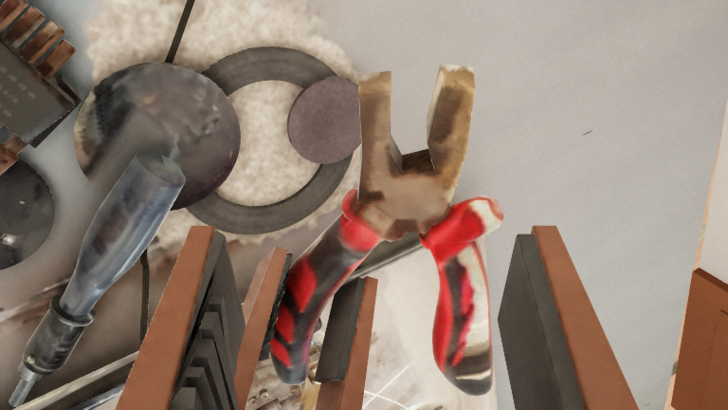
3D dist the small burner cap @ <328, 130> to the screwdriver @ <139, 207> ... 5 inches
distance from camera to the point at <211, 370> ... 4 inches
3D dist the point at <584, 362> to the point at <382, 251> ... 13 inches
